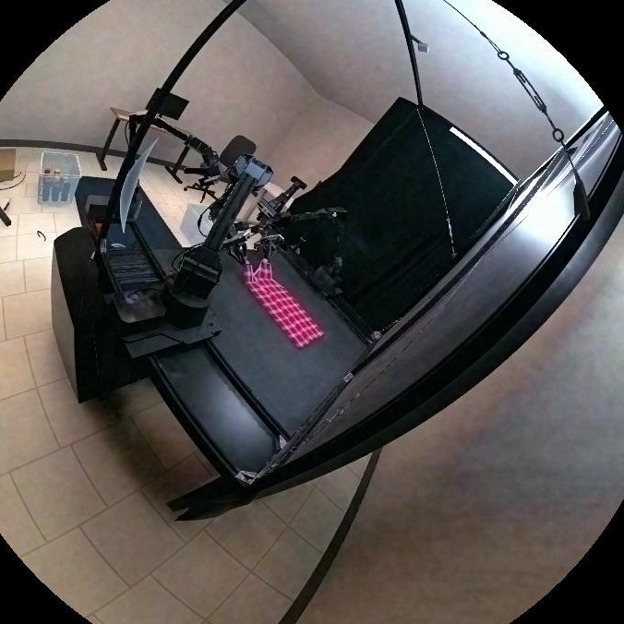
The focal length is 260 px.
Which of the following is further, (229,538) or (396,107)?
(396,107)

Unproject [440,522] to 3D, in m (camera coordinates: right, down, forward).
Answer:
(0.551, 0.866, 0.712)

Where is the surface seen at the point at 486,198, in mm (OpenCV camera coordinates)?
(968, -628, 1081)

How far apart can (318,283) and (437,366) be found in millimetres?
1136

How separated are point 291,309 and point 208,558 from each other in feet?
3.884

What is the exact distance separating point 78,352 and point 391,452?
197.3 centimetres

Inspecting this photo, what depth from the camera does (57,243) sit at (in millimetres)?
622

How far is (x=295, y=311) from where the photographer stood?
41.77 inches

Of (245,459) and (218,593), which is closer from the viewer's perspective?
(245,459)

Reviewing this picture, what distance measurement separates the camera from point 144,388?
3.549 ft

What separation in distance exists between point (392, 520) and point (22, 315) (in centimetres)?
222.6

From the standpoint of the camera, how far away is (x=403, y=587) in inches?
19.19

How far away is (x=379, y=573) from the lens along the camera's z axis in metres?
0.628

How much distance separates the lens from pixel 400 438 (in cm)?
175.3

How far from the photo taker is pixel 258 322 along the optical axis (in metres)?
0.847

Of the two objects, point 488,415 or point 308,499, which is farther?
point 308,499

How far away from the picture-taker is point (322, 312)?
1243mm

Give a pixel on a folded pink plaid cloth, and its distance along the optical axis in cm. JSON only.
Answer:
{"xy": [293, 327], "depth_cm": 95.0}
